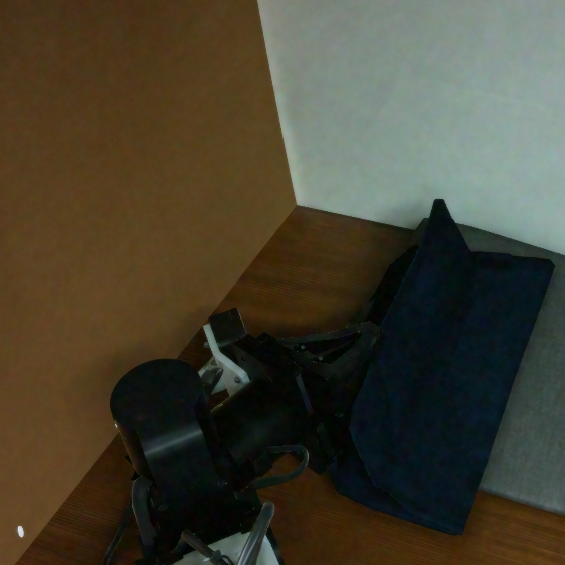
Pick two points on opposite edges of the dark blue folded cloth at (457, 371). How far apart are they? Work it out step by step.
Physical span ≈ 11.5 cm
Endpoints: (373, 342), (510, 390)
Span in the image = √((510 - 373)² + (390 - 342)²) = 145 px
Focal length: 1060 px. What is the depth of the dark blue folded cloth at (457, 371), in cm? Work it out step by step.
Depth = focal length × physical span / span in the image = 1060 × 11.5 / 145 = 84.1 cm
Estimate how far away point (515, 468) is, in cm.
77.8
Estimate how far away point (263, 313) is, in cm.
94.1
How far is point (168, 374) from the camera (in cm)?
65.9
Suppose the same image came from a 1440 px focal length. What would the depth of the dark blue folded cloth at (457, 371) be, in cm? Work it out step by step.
Depth = focal length × physical span / span in the image = 1440 × 11.5 / 145 = 114.2 cm
